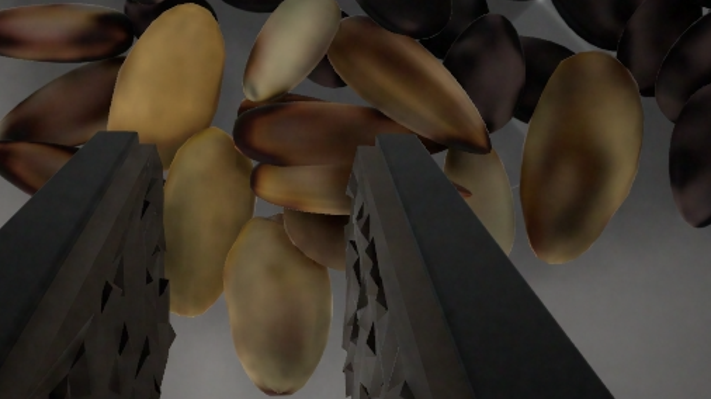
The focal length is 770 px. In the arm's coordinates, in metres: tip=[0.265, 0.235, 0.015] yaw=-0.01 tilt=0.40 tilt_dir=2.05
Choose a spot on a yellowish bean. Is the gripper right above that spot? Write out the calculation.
Yellowish bean: pixel (274, 302)
Spot straight below the gripper: (281, 243)
Gap right in the image ≈ 0.000 m
Gap up in the image ≈ -0.007 m
Image right, in the arm's axes = (cos(yaw), sin(yaw)) = (cos(-0.01), sin(-0.01)) = (1.000, -0.010)
Image up, in the arm's axes = (-sin(yaw), cos(yaw)) = (0.010, 1.000)
Move = gap right * image right + gap up * image up = 0.000 * (1.000, -0.010) + (-0.007) * (0.010, 1.000) = (0.000, -0.007) m
New position = tip + move = (0.265, 0.235) + (0.000, -0.007) = (0.265, 0.228) m
Distance to move = sqrt(0.000^2 + (-0.007)^2) = 0.007 m
Lined up (within 0.02 m)? 0.007 < 0.02, so yes
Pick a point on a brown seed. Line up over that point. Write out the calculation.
Brown seed: pixel (439, 107)
Spot straight below the gripper: (281, 243)
Gap right in the image ≈ 0.019 m
Gap up in the image ≈ 0.016 m
Image right, in the arm's axes = (cos(yaw), sin(yaw)) = (cos(-0.01), sin(-0.01)) = (1.000, -0.010)
Image up, in the arm's axes = (-sin(yaw), cos(yaw)) = (0.010, 1.000)
Move = gap right * image right + gap up * image up = 0.019 * (1.000, -0.010) + 0.016 * (0.010, 1.000) = (0.019, 0.016) m
New position = tip + move = (0.265, 0.235) + (0.019, 0.016) = (0.284, 0.251) m
Distance to move = sqrt(0.019^2 + 0.016^2) = 0.025 m
Already lined up (within 0.02 m)? 0.025 >= 0.02, so no
